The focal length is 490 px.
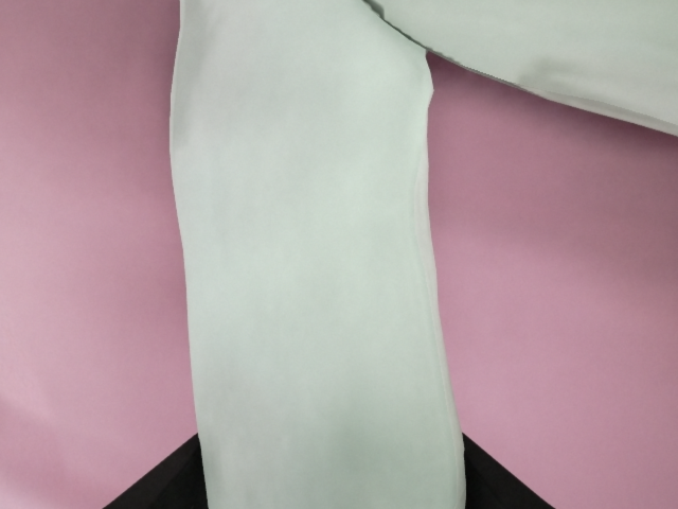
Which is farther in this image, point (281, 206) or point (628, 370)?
point (628, 370)

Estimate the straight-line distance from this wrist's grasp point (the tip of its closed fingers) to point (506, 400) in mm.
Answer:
81

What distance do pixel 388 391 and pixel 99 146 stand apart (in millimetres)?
144

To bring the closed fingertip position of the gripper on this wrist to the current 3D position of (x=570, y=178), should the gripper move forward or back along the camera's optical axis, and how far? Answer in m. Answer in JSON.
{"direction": "forward", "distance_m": 0.025}

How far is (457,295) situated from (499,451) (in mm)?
62

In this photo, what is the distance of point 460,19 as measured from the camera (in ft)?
0.275

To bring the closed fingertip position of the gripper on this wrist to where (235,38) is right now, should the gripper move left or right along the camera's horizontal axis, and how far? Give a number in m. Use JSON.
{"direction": "left", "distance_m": 0.018}

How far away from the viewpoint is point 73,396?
0.231 meters

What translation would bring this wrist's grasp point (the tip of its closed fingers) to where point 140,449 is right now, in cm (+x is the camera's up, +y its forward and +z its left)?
(-4.7, 12.2, 9.2)

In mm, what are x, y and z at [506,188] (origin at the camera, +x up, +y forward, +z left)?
(19, 140, -48)

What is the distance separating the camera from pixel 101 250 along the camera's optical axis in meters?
0.191

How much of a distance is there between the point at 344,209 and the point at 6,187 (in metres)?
0.168

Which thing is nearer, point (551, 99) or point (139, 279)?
point (551, 99)

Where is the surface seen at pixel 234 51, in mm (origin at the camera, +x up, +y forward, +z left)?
(39, 95, 20)

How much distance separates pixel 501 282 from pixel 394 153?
0.242 ft

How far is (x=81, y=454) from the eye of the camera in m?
0.245

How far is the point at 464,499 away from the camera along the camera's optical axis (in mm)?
91

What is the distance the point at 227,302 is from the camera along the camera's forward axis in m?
0.094

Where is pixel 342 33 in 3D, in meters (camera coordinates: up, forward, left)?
(0.040, 0.088, -0.001)

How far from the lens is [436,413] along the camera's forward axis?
0.089 m

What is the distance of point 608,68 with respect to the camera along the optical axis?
8.4 cm

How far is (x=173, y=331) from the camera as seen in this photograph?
19.8cm

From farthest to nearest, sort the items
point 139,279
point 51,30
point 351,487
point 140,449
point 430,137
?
point 140,449, point 139,279, point 51,30, point 430,137, point 351,487

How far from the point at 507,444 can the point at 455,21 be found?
143 millimetres

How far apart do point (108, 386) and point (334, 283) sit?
176 mm

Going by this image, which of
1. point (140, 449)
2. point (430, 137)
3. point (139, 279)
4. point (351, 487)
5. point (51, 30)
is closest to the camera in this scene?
point (351, 487)

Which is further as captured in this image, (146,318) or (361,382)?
(146,318)
